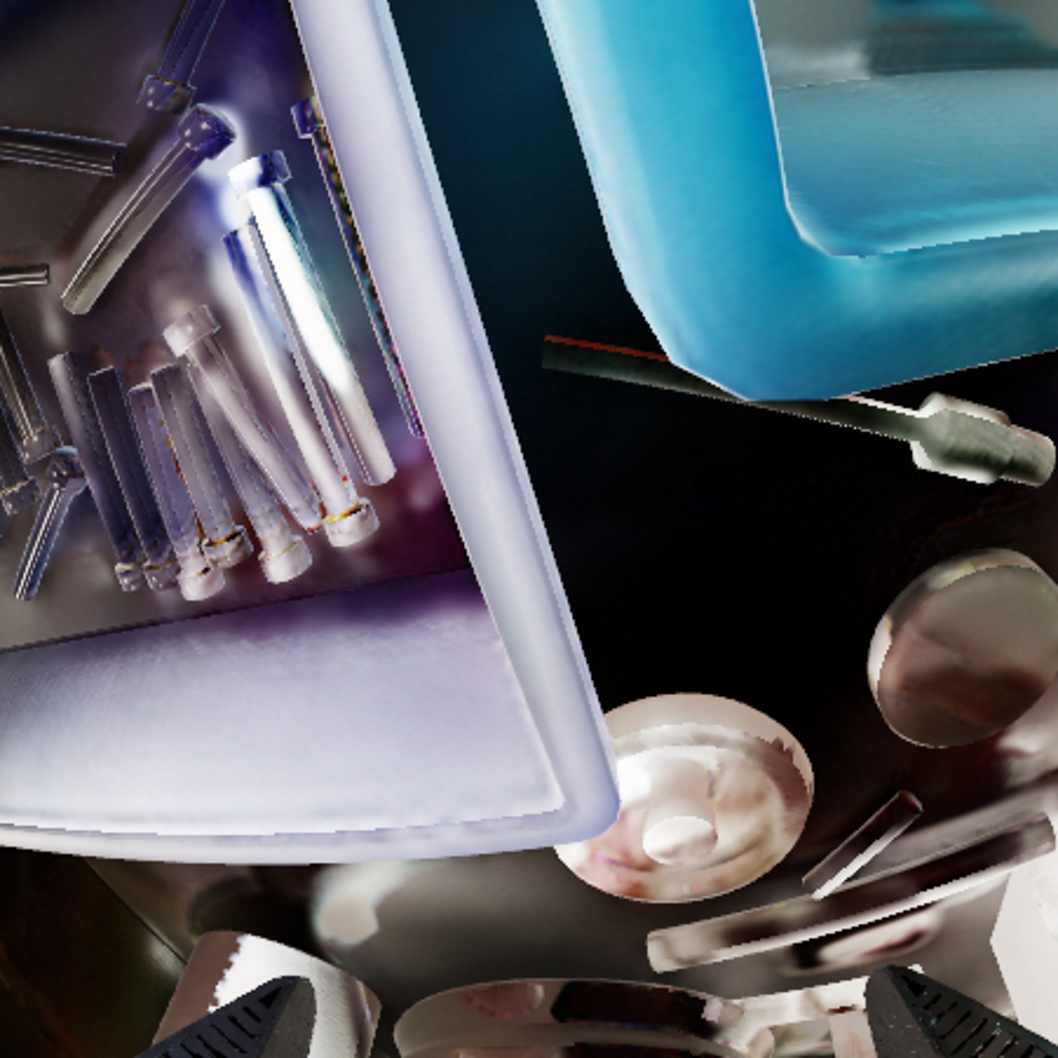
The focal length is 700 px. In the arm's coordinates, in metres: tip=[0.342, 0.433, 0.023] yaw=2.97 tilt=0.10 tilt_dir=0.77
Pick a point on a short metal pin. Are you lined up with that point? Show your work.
Short metal pin: at (841, 864)
Going straight down, the gripper lands at: (599, 684)
Gap right in the image ≈ 0.078 m
Gap up in the image ≈ -0.066 m
Image right, in the arm's axes = (cos(yaw), sin(yaw)) = (cos(2.97), sin(2.97)) = (-0.985, 0.171)
Image up, in the arm's axes = (-sin(yaw), cos(yaw)) = (-0.171, -0.985)
Move = gap right × image right + gap up × image up = 0.078 × (-0.985, 0.171) + (-0.066) × (-0.171, -0.985) = (-0.066, 0.078) m
Goal = tip + move = (0.342, 0.433) + (-0.066, 0.078) = (0.276, 0.511) m
Length of the move = √((-0.066)² + 0.078²) = 0.102 m
Lined up (within 0.02 m)? 0.102 ≥ 0.02, so no
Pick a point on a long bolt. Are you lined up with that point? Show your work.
Long bolt: at (109, 160)
Going straight down, the gripper lands at: (599, 684)
Gap right in the image ≈ -0.102 m
Gap up in the image ≈ 0.132 m
Image right, in the arm's axes = (cos(yaw), sin(yaw)) = (cos(2.97), sin(2.97)) = (-0.985, 0.171)
Image up, in the arm's axes = (-sin(yaw), cos(yaw)) = (-0.171, -0.985)
Move = gap right × image right + gap up × image up = -0.102 × (-0.985, 0.171) + 0.132 × (-0.171, -0.985) = (0.078, -0.147) m
Goal = tip + move = (0.342, 0.433) + (0.078, -0.147) = (0.420, 0.286) m
Length of the move = √(0.078² + (-0.147)²) = 0.166 m
Lined up (within 0.02 m)? 0.166 ≥ 0.02, so no
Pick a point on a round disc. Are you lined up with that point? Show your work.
Round disc: at (984, 674)
Going straight down, the gripper lands at: (599, 684)
Gap right in the image ≈ 0.095 m
Gap up in the image ≈ 0.013 m
Image right, in the arm's axes = (cos(yaw), sin(yaw)) = (cos(2.97), sin(2.97)) = (-0.985, 0.171)
Image up, in the arm's axes = (-sin(yaw), cos(yaw)) = (-0.171, -0.985)
Move = gap right × image right + gap up × image up = 0.095 × (-0.985, 0.171) + 0.013 × (-0.171, -0.985) = (-0.096, 0.003) m
Goal = tip + move = (0.342, 0.433) + (-0.096, 0.003) = (0.246, 0.436) m
Length of the move = √((-0.096)² + 0.003²) = 0.096 m
Lined up (within 0.02 m)? 0.096 ≥ 0.02, so no
